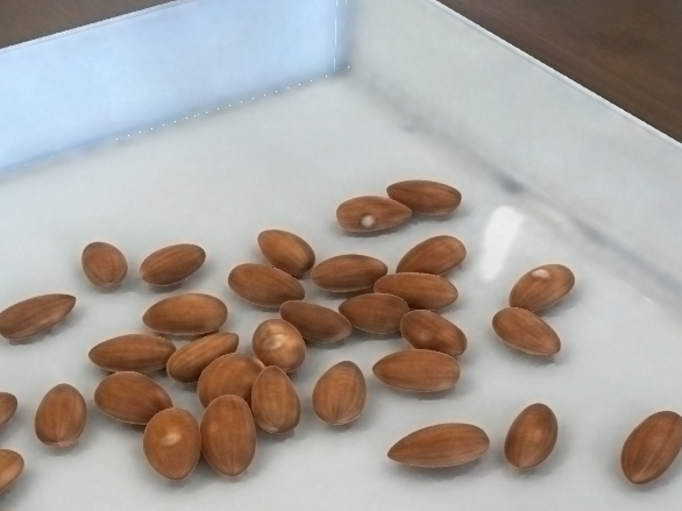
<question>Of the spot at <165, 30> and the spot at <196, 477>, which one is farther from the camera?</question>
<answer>the spot at <165, 30></answer>
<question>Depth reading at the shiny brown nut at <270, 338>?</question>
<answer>0.358 metres</answer>
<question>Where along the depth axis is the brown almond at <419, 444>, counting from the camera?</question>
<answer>0.323 metres</answer>
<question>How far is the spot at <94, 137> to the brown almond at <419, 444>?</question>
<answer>0.179 metres</answer>
